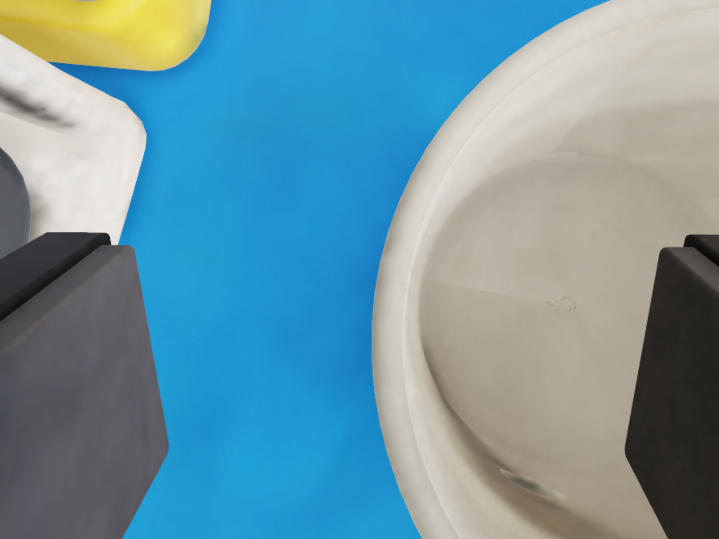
<question>Which is farther out, point (643,286) or point (443,209)?</question>
<answer>Point (643,286).</answer>
<question>Is point (559,218) at a shallower depth than point (41,459)? True or false?</question>
<answer>False.</answer>
<question>Tell me the distance from the viewpoint to point (430,460).</question>
<answer>About 6.7 centimetres.</answer>
<question>In this image, is point (72,320) over 10 centimetres away from the camera? True or false?</question>
<answer>False.</answer>
<question>Depth of point (521,289) from the viewer?</question>
<answer>About 15.0 centimetres.</answer>
<question>If I drew a straight line from point (643,286) to point (72,320), how long would it be?</question>
<answer>About 13.4 centimetres.</answer>
